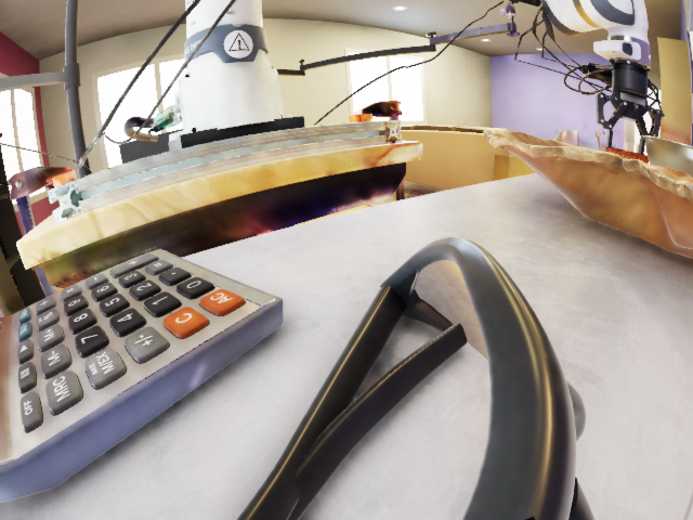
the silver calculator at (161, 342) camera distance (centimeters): 6.9
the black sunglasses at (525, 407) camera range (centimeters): 1.6
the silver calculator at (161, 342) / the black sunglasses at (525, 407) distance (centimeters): 8.0
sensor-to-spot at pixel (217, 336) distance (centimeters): 7.6
